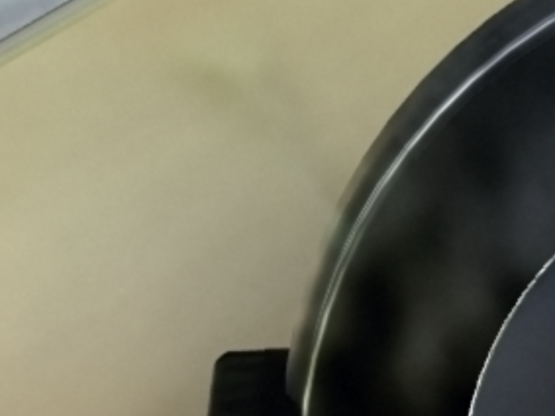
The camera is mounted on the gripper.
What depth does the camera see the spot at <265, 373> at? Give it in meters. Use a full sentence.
The camera sees the spot at <265, 373> at a depth of 0.149 m.

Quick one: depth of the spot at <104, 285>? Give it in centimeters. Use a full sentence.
The distance from the camera to the spot at <104, 285> is 27.3 cm.

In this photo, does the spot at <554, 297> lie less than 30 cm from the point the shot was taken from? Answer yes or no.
Yes

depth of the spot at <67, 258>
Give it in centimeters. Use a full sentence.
The z-distance from the camera to the spot at <67, 258> is 27.2 cm.

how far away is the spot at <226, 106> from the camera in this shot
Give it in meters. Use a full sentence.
From the viewpoint of this photo, the spot at <226, 106> is 0.264 m away.

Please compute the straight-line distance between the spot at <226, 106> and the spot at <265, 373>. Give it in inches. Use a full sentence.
The segment joining the spot at <226, 106> and the spot at <265, 373> has a length of 4.7 in.

